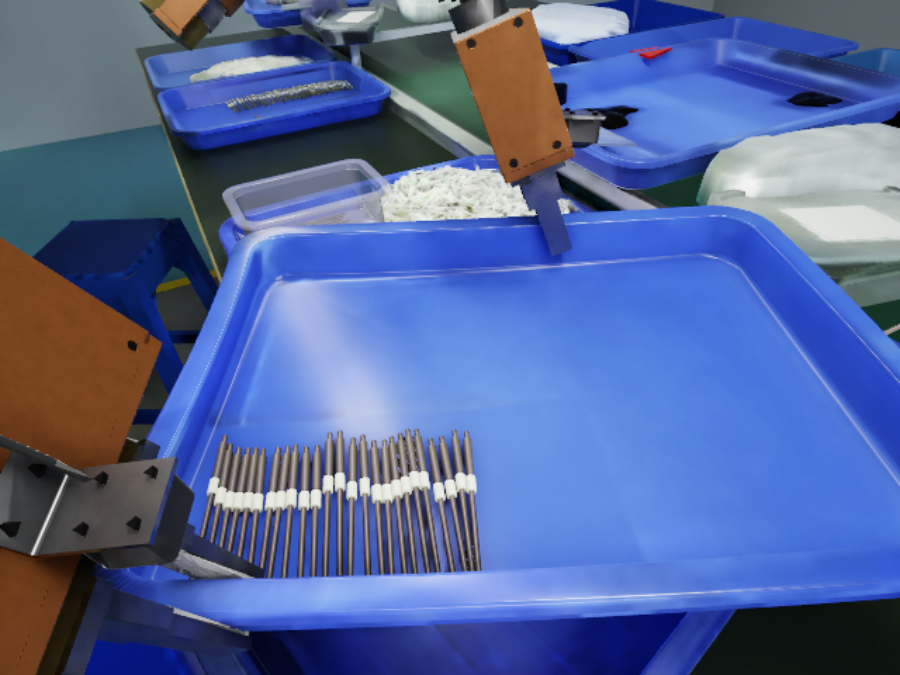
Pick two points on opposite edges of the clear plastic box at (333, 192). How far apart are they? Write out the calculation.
True size ~ 18.9 cm
Endpoints: (225, 204), (392, 187)
Apparent size = sqrt((392 - 225)**2 + (204 - 187)**2) = 168 px
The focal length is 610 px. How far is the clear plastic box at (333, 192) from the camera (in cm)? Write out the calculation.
Distance = focal length * true size / apparent size = 610 * 18.9 / 168 = 68.6 cm
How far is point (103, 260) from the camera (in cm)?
132.0
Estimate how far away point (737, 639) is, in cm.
36.2
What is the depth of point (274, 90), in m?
1.266
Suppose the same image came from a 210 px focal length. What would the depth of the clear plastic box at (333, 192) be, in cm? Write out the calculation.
Distance = focal length * true size / apparent size = 210 * 18.9 / 168 = 23.6 cm
